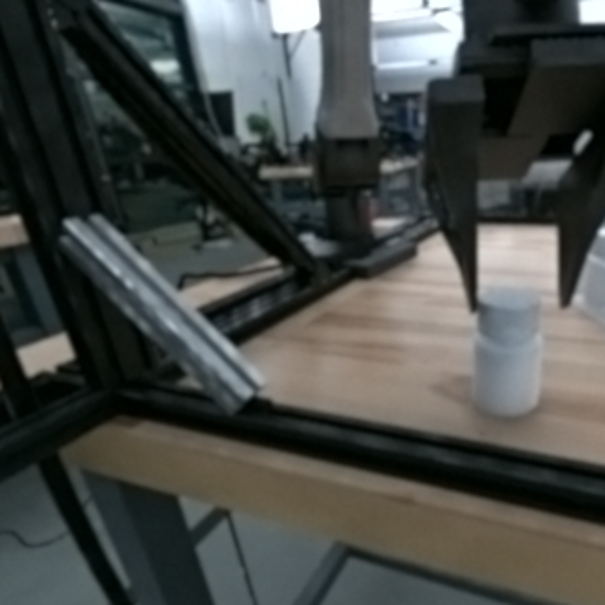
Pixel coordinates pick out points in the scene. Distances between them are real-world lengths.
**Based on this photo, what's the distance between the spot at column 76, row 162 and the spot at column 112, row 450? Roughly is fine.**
Just about 18 cm.

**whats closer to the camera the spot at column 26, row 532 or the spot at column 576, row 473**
The closer one is the spot at column 576, row 473.

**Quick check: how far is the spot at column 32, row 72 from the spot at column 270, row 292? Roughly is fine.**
Looks like 29 cm.

